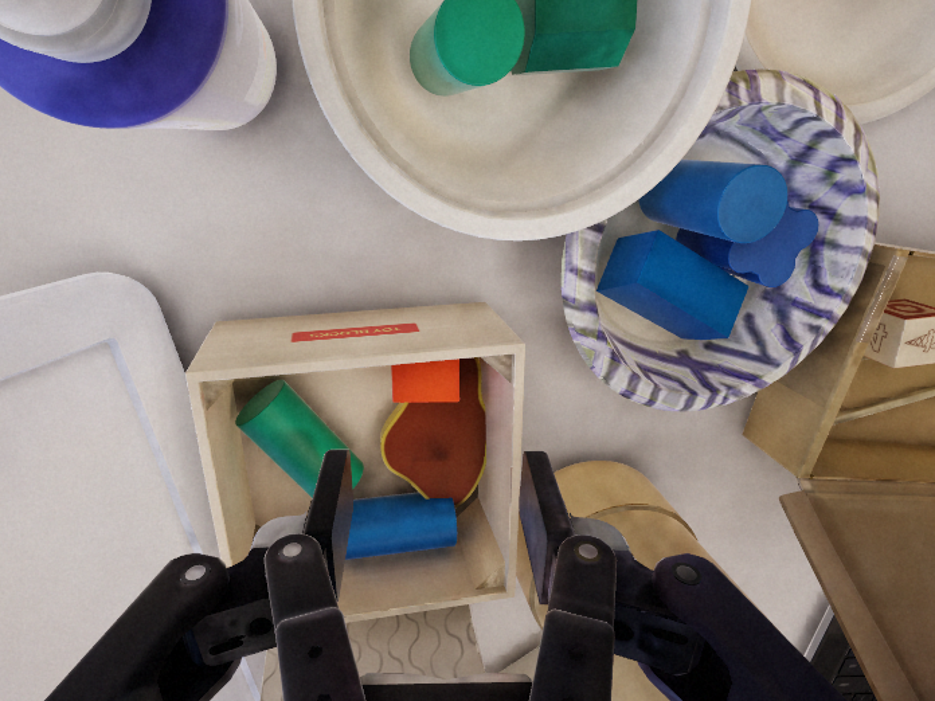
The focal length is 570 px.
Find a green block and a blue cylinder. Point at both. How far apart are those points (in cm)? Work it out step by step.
Green block: at (478, 15), depth ≈ 17.8 cm
Blue cylinder: at (433, 523), depth ≈ 28.7 cm
Difference in the image plane ≈ 19.1 cm
Depth difference = 28.7 − 17.8 = 10.9 cm
Straight-line distance = √(difference in the image plane² + depth difference²) = √(19.1² + 10.9²) = 22.0 cm
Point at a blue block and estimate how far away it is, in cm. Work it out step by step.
Pixel: (762, 191)
Edges: (710, 236), (715, 161)
Size in the image = √((715 − 710)² + (236 − 161)²) = 75 px
Actual size ≈ 3.0 cm
Distance = focal length × actual size / size in the image = 570 × 3.0 / 75 = 22.8 cm
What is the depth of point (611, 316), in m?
0.291
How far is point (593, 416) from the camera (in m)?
0.317
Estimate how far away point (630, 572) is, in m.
0.123
